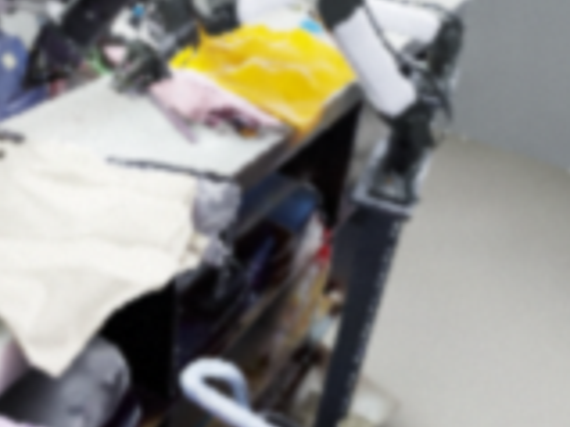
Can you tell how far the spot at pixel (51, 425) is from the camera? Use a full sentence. The distance from the camera to the spot at pixel (51, 425) comes out to 1.04 m.
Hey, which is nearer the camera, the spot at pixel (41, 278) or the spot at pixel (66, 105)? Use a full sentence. Between the spot at pixel (41, 278) and the spot at pixel (66, 105), the one closer to the camera is the spot at pixel (41, 278).
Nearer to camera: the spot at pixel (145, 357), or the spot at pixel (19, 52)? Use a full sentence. Of the spot at pixel (145, 357) and the spot at pixel (19, 52), the shallower in depth is the spot at pixel (145, 357).
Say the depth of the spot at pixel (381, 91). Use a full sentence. The z-distance from the camera to the spot at pixel (381, 91) is 0.99 m.
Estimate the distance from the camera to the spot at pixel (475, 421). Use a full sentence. From the lens, the spot at pixel (475, 421) is about 2.24 m away.
